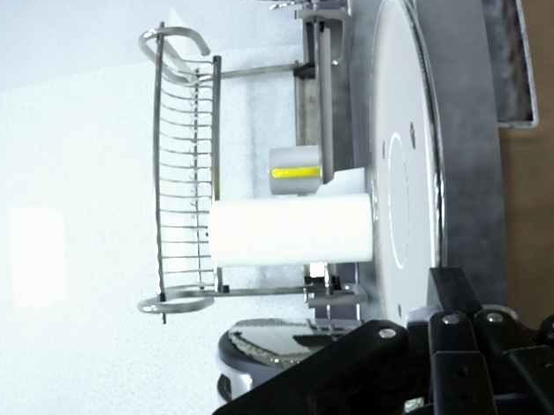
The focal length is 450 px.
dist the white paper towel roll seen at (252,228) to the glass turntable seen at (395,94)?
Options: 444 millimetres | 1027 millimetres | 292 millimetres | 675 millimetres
292 millimetres

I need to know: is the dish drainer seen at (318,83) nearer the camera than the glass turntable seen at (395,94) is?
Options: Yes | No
No

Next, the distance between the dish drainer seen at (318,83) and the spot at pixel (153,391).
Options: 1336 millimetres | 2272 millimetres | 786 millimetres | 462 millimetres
786 millimetres

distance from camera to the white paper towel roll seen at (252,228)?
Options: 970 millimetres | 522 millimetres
522 millimetres

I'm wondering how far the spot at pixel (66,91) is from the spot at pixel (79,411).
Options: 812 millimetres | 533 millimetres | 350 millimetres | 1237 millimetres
812 millimetres

